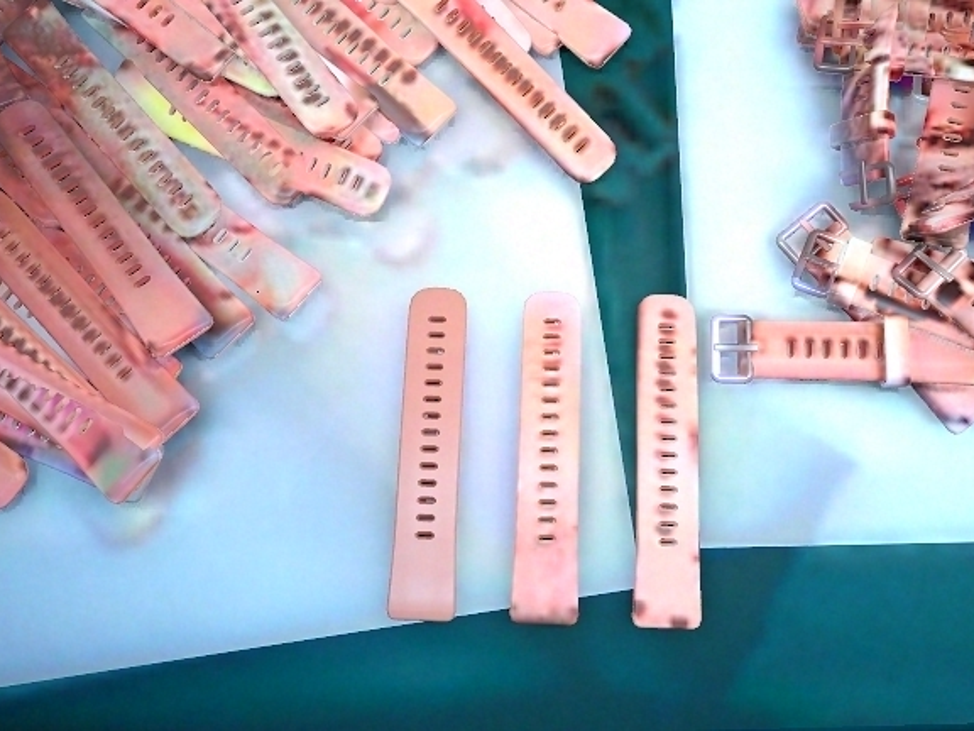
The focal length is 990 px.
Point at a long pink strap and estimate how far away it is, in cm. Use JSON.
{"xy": [411, 567], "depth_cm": 29.2}
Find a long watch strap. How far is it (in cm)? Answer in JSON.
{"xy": [675, 577], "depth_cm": 29.1}
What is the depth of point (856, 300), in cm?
31.0
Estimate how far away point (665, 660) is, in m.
0.290
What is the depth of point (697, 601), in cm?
29.0
